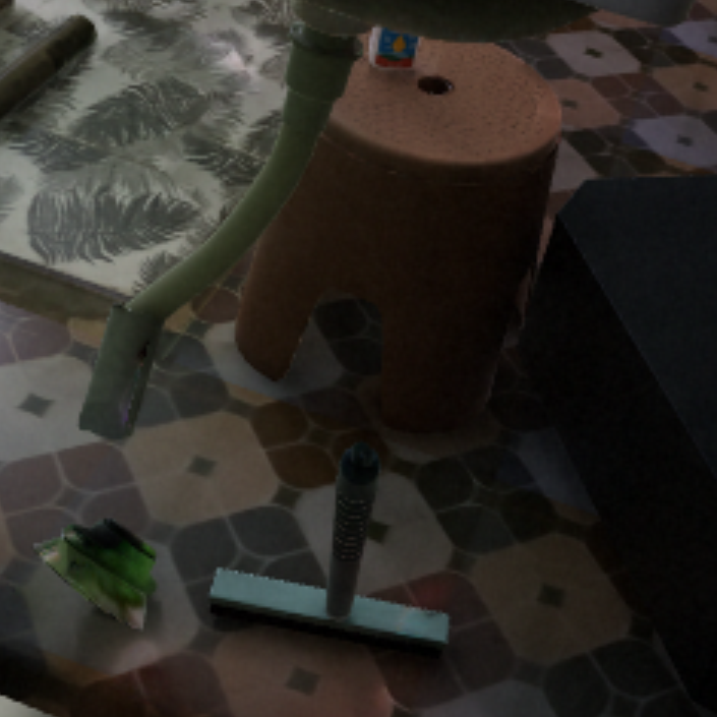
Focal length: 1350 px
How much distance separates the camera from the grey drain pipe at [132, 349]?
1.00 meters

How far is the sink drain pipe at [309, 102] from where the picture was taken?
0.90 meters

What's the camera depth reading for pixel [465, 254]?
1.42 meters

